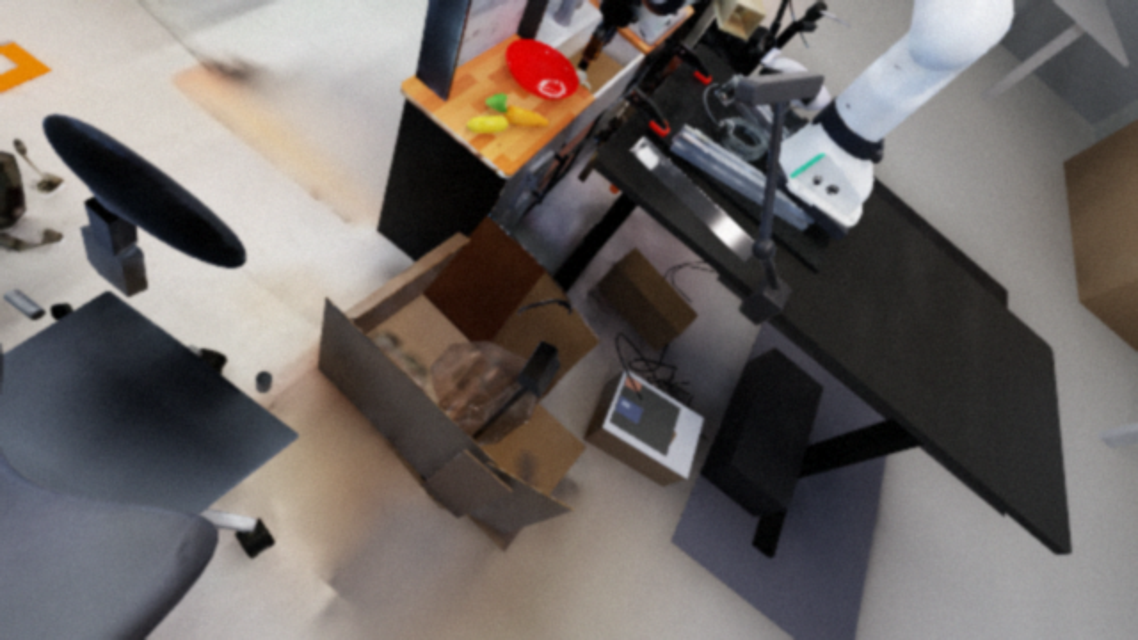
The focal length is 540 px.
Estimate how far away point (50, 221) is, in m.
1.227
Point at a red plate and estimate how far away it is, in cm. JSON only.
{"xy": [528, 56], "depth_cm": 127.4}
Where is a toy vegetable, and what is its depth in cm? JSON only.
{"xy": [514, 114], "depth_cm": 112.0}
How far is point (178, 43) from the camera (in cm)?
155.8
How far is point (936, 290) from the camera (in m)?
1.267
